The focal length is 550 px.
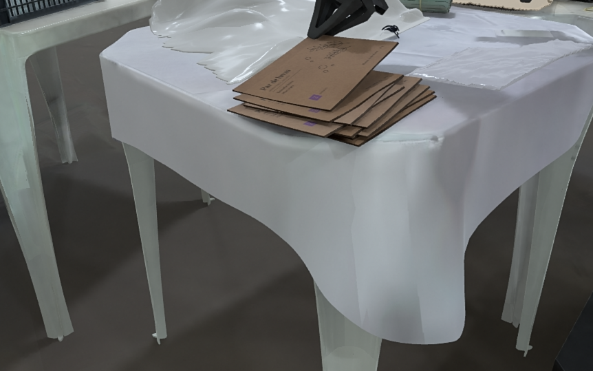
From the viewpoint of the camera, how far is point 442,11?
1.038m

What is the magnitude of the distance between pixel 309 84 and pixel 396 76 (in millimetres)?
116

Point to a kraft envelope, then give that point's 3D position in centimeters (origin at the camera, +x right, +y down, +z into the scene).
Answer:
[382, 80], at (10.3, -12.6, 65.8)

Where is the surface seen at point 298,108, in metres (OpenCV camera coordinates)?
(0.003, -0.082, 0.584)

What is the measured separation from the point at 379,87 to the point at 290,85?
10.3cm

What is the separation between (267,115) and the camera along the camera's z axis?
57.8 centimetres

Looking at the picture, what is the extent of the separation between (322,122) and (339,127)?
0.021 meters

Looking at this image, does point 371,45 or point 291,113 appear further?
point 371,45

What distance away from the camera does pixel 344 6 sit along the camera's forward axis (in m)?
0.700

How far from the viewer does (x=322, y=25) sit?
721 mm

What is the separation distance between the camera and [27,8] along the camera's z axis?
1113mm

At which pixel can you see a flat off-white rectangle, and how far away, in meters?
(536, 33), 0.904 meters

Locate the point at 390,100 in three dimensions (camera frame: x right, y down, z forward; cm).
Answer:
(10.5, -9.5, 61.6)

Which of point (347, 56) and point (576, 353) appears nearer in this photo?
point (347, 56)

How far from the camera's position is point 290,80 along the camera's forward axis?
0.640 m

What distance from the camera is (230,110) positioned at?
1.935ft

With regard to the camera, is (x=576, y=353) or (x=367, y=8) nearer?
(x=367, y=8)

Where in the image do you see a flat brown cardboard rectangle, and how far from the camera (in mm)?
[296, 81], 635 mm

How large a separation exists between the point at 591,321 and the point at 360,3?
670mm

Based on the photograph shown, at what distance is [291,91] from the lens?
2.024 ft
